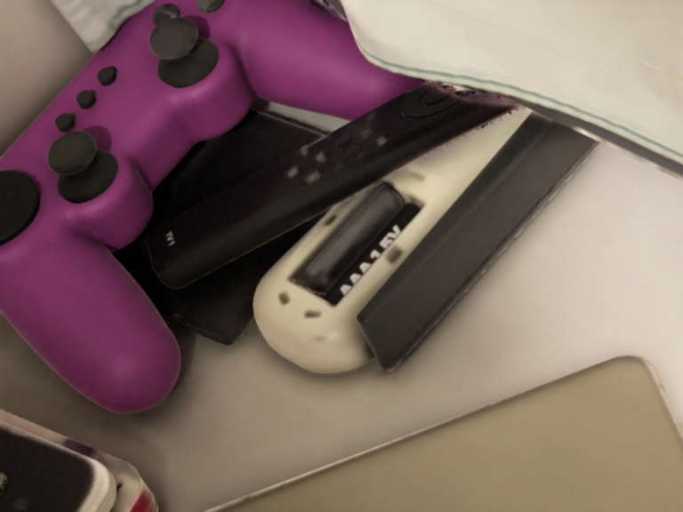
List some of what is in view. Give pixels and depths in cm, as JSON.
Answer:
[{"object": "black remote control", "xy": [313, 181], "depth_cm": 60.0}, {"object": "dark panel", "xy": [506, 211], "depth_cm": 59.2}]

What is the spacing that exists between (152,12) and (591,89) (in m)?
0.179

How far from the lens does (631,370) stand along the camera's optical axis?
556mm

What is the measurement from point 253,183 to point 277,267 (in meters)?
0.034

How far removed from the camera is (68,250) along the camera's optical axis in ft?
1.969

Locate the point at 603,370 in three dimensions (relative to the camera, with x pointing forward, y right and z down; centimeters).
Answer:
(55.9, 7.8, 3.4)

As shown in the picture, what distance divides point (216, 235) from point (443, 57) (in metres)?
0.095

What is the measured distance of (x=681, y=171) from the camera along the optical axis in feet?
1.781

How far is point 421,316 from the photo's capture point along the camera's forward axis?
0.584 m

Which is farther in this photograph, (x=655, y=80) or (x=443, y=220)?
(x=443, y=220)

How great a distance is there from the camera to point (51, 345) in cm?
59.2

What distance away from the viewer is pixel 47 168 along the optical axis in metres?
0.619

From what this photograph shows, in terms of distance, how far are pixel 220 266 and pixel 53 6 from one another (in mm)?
109

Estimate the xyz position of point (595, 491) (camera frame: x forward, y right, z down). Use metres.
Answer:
(0.536, 0.072, 0.067)

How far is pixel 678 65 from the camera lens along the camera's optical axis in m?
0.492

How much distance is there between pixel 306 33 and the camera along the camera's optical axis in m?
0.628

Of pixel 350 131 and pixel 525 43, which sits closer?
pixel 525 43

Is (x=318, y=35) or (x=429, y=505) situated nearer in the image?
(x=429, y=505)
